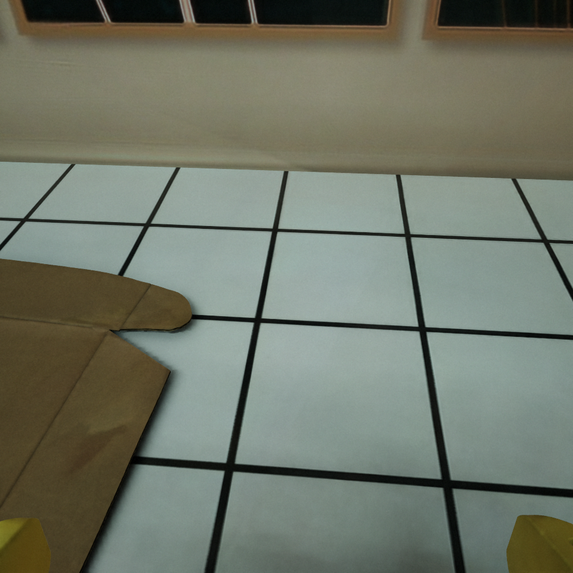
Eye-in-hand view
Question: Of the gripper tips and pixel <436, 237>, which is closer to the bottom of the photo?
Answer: The gripper tips are closer to the bottom edge than pixel <436, 237>.

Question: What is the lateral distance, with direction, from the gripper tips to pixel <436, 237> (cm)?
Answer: The lateral move that lines the hand up with pixel <436, 237> is 11.4 cm right.

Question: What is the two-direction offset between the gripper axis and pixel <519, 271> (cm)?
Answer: To center pixel <519, 271> on the tool axis, the gripper moves 16.1 cm right and 7.7 cm down.

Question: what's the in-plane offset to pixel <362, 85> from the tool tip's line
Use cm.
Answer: Aiming the tool tip at pixel <362, 85> without moving forward requires 7.0 cm right and 1.8 cm up.

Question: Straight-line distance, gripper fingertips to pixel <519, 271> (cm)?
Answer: Distance from the fingertips to pixel <519, 271>: 31.0 cm.

